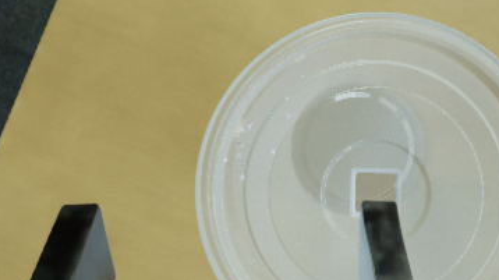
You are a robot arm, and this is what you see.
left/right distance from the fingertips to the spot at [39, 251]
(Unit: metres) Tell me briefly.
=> For the spot at [39, 251]: 0.108 metres to the left.
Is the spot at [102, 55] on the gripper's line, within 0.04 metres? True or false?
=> false
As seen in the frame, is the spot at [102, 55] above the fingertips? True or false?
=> True.
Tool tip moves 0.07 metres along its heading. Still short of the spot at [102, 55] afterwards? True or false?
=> true
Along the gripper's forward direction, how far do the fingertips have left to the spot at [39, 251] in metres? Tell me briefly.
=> The spot at [39, 251]: 0.119 metres.
